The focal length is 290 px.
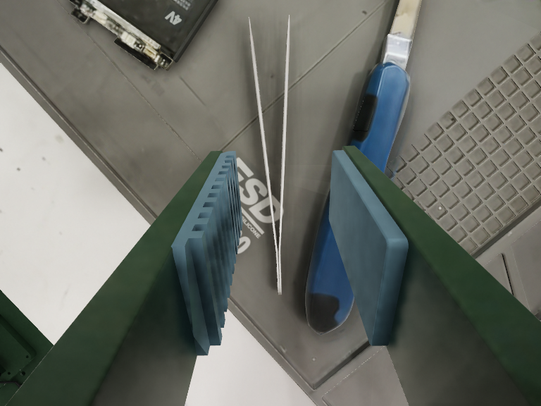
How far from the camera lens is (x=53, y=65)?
14.7cm

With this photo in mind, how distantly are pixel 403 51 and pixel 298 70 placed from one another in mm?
48

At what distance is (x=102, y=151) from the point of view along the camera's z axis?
15.0 cm

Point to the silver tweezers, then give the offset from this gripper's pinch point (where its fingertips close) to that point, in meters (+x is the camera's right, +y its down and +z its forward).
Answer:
(260, 111), offset (-0.009, -0.039, 0.050)

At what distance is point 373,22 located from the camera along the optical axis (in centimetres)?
14.2

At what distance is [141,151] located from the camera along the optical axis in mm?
150

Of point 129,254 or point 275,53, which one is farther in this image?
point 275,53

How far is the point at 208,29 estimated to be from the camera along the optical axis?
145 mm

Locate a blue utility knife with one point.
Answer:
(387, 99)

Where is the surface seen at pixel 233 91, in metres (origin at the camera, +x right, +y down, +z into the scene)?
(-0.018, -0.056, 0.147)

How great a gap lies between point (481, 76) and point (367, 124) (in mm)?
64

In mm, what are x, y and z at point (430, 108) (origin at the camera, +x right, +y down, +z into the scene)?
(79, -47, 145)

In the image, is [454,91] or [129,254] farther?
[454,91]

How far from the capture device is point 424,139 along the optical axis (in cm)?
14.7

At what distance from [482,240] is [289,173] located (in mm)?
104

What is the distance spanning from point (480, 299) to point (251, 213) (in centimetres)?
12.4

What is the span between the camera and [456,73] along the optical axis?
143 mm

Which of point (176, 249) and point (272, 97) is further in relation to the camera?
point (272, 97)

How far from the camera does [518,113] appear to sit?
5.67 inches
